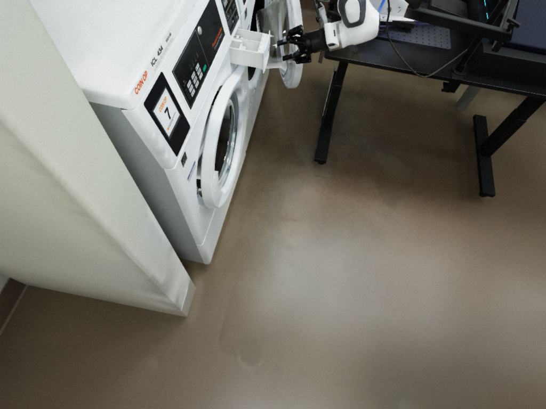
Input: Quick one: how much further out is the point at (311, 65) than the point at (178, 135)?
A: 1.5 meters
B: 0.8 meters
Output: A
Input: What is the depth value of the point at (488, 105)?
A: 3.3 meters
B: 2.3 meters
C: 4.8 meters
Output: B
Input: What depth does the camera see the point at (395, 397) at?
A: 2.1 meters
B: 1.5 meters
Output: B
